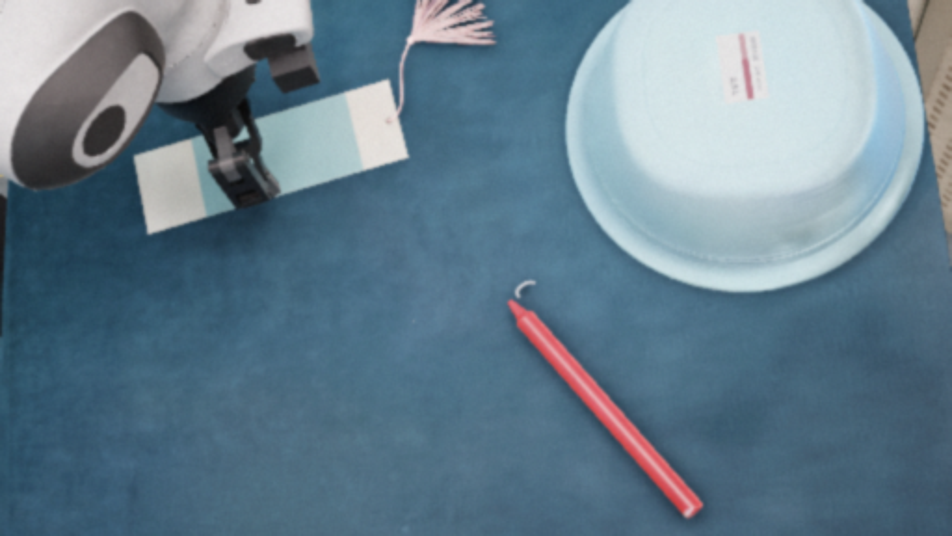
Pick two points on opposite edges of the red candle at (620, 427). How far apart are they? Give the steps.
Real size ≈ 19.3 cm
Edges: (509, 301), (695, 511)
Size in the image = √((695 - 509)² + (511 - 301)²) = 281 px
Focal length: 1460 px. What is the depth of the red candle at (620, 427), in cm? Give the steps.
Distance = focal length × real size / size in the image = 1460 × 19.3 / 281 = 100.3 cm
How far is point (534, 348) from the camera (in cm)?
102.5
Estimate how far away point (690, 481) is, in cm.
98.2
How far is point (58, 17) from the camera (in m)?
0.750
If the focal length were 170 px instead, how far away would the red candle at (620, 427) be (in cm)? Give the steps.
Distance = focal length × real size / size in the image = 170 × 19.3 / 281 = 11.7 cm
